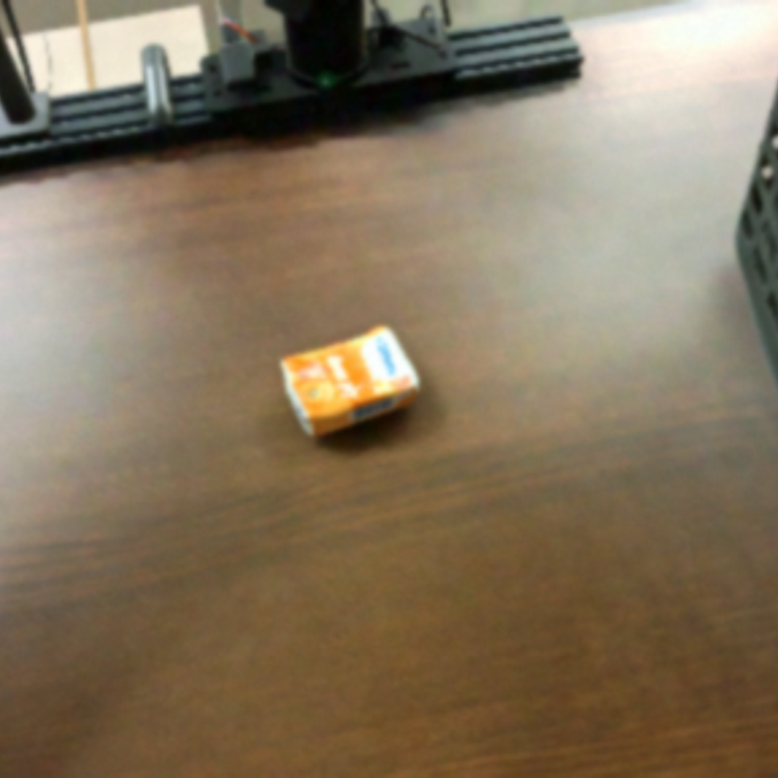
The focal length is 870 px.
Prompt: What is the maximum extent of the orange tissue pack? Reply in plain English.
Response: 3.0 inches, roughly.

